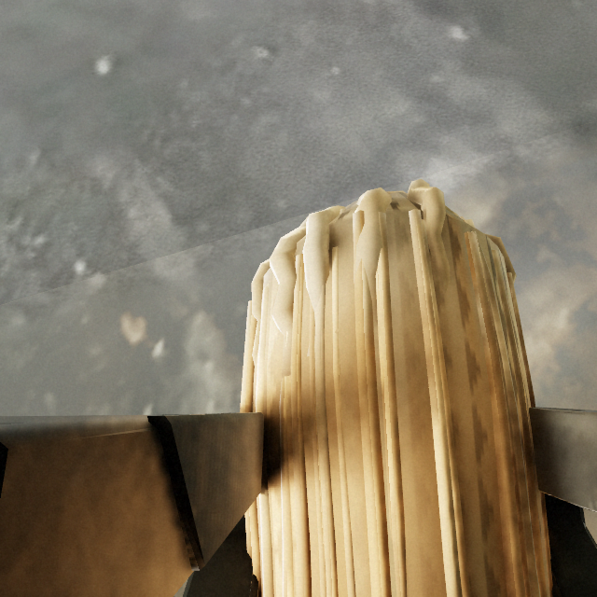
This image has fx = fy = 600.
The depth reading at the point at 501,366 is 7.0 centimeters.
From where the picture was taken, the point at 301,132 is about 29.1 centimeters away.
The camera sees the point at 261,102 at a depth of 30.0 centimeters.
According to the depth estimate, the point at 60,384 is 22.2 centimeters from the camera.
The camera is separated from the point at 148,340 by 23.3 centimeters.
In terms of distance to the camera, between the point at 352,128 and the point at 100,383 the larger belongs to the point at 352,128.
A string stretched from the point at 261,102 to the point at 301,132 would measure 2.8 centimeters.
